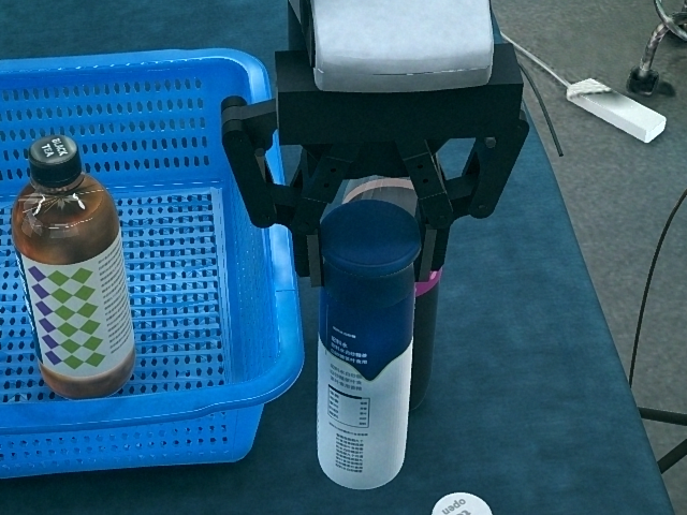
d(the white power strip @ (x=617, y=105), the point at (x=163, y=58)) (metres): 1.517
measured depth of the blue basket @ (x=259, y=270) (metres): 0.928
farther from lens, the brown tea bottle @ (x=63, y=287) or the white power strip @ (x=617, y=105): white power strip
distance camera to the point at (x=163, y=58) (metres): 1.054
